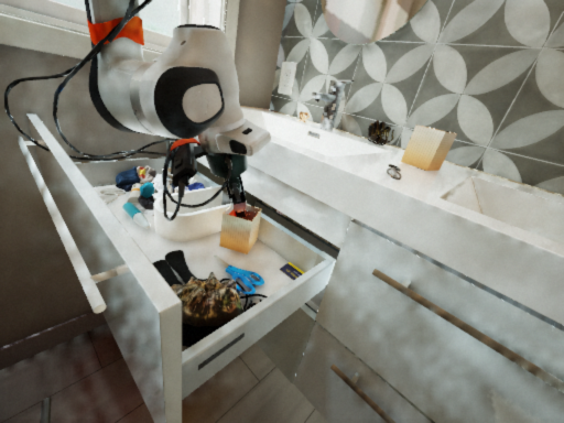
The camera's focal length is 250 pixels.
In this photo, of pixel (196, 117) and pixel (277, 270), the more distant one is pixel (277, 270).
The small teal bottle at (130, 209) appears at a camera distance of 606 millimetres.
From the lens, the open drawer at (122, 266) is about 241 millimetres away.
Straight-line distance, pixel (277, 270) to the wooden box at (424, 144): 416 millimetres.
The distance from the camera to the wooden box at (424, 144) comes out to 524 millimetres.
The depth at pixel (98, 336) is 956 millimetres.
